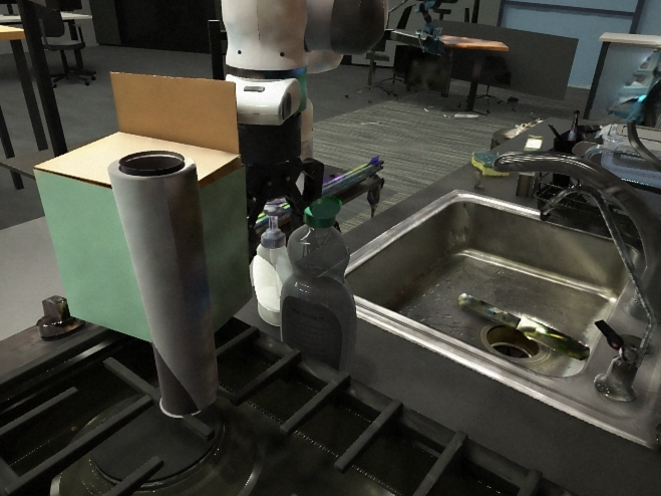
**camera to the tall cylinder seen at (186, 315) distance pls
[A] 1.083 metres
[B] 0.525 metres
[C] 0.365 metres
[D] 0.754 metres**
[C]

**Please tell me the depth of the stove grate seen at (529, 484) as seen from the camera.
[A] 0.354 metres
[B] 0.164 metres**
[A]

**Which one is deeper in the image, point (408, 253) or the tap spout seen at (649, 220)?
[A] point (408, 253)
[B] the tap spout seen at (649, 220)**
[A]

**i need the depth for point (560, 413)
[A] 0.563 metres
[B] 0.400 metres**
[A]

